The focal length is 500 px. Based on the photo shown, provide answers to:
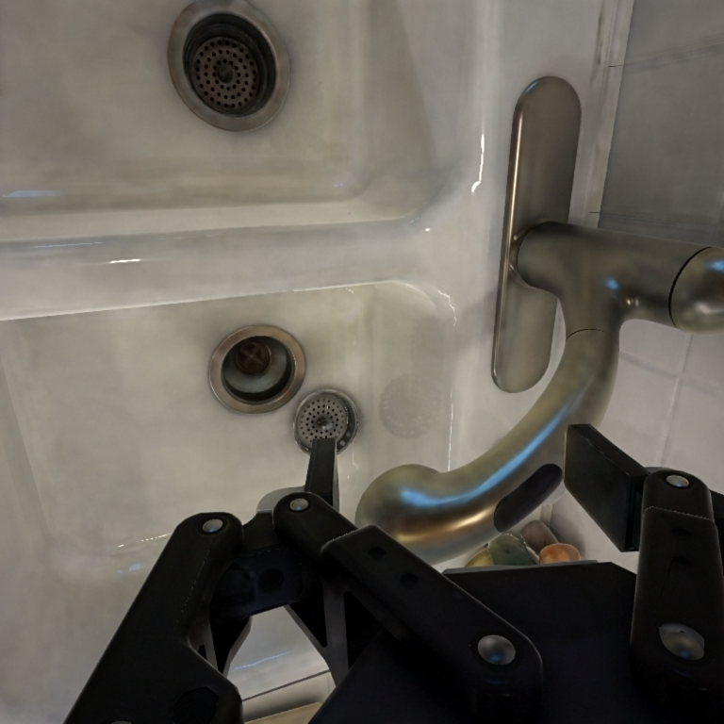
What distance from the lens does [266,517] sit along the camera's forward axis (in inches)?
4.74

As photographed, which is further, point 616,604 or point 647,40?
point 647,40

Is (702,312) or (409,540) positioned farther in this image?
(702,312)

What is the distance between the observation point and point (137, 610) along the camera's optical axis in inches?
3.32

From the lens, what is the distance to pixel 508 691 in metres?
0.063

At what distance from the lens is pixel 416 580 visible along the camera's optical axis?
0.082 meters

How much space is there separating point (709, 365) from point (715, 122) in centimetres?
16.5

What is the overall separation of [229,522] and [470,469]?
16.1cm

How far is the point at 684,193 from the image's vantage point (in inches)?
14.24

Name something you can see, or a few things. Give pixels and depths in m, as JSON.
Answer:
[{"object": "faucet", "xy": [486, 501], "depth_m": 0.232}, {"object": "sink strainer", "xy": [323, 419], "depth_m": 0.644}]

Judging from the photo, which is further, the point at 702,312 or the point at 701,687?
the point at 702,312

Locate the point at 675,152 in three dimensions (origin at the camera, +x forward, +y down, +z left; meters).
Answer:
(0.364, -0.151, -0.226)

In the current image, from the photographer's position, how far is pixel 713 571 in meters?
0.081

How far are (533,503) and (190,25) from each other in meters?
0.502

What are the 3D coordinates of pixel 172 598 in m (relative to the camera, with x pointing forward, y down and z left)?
(0.087, 0.041, 0.033)

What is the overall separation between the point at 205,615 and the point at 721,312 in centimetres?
29.9

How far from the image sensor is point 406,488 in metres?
0.244

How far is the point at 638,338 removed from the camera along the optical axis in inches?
16.33
